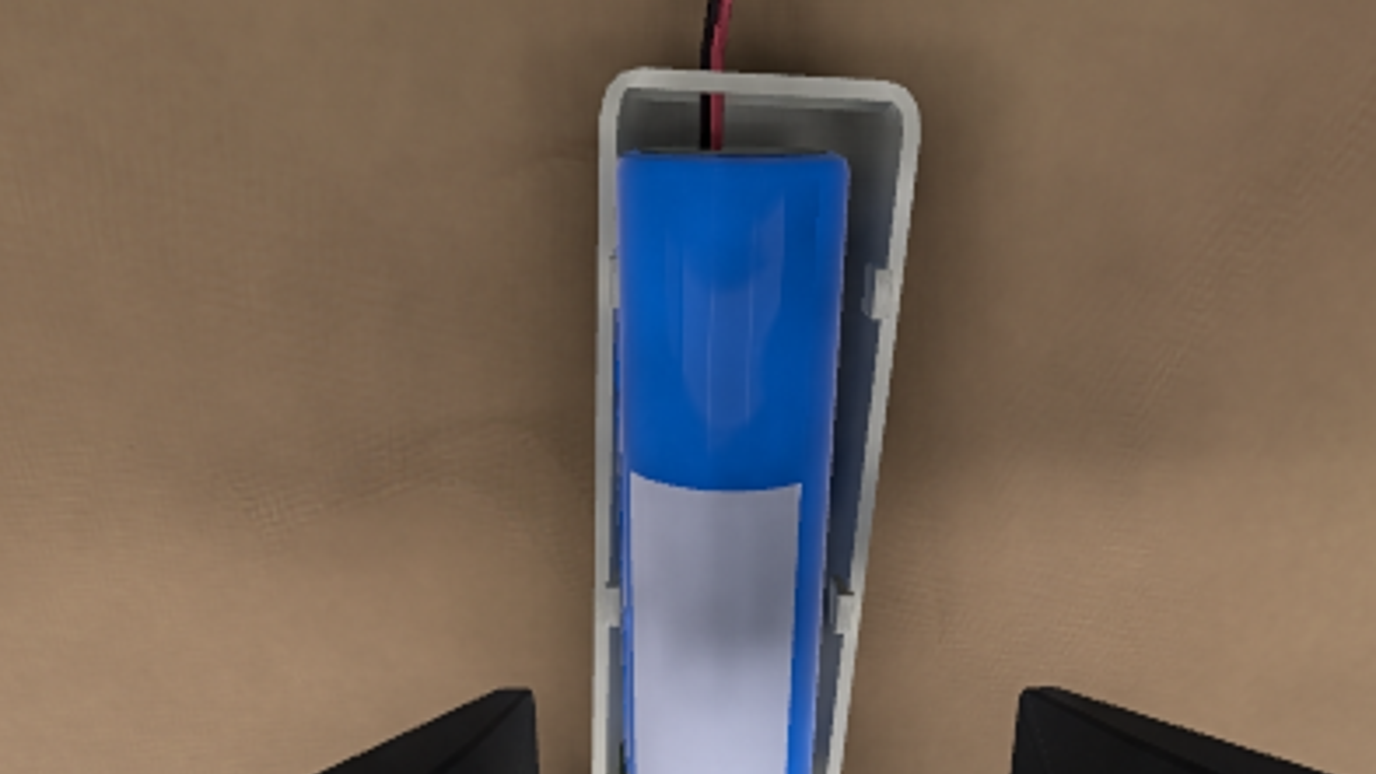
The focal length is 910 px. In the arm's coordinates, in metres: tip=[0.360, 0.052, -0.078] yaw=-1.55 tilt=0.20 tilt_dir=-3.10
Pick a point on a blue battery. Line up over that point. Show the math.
Blue battery: pixel (695, 397)
Where the gripper would land: (757, 602)
Offset right in the image ≈ -0.006 m
Offset up in the image ≈ 0.021 m
Image right, in the arm's axes = (cos(yaw), sin(yaw)) = (cos(-1.55), sin(-1.55)) = (0.021, -1.000)
Image up, in the arm's axes = (-sin(yaw), cos(yaw)) = (1.000, 0.021)
Move = offset right × image right + offset up × image up = -0.006 × (0.021, -1.000) + 0.021 × (1.000, 0.021) = (0.021, 0.006) m
Target = tip + move = (0.360, 0.052) + (0.021, 0.006) = (0.381, 0.058) m
Distance to move = √(0.021² + 0.006²) = 0.022 m
Lined up to begin with (within 0.02 m)? 0.022 ≥ 0.02, so no
